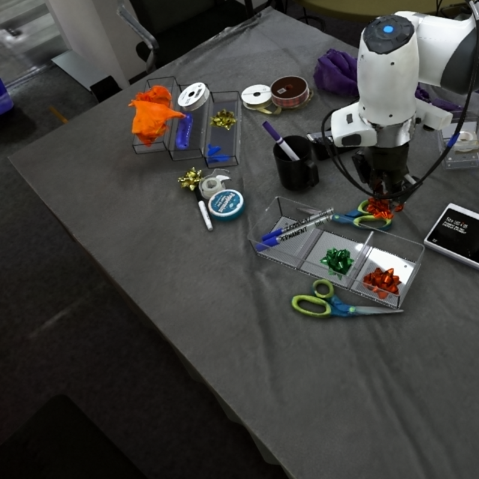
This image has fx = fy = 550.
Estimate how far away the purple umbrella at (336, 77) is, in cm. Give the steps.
True span ~ 11.6 cm
Opposite edges: (335, 94), (339, 51)
Span in pixels = sqrt((339 - 335)**2 + (94 - 51)**2) = 43 px
Distance = focal length * true span / span in pixels = 550 * 11.6 / 43 = 148.4 cm
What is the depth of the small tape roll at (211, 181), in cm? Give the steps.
True span ~ 8.2 cm
Opposite edges: (201, 193), (229, 172)
Span in pixels = sqrt((229 - 201)**2 + (193 - 172)**2) = 35 px
Distance = focal length * true span / span in pixels = 550 * 8.2 / 35 = 128.9 cm
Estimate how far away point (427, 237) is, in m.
1.104
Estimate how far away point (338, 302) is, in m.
1.037
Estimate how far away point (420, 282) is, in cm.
106.1
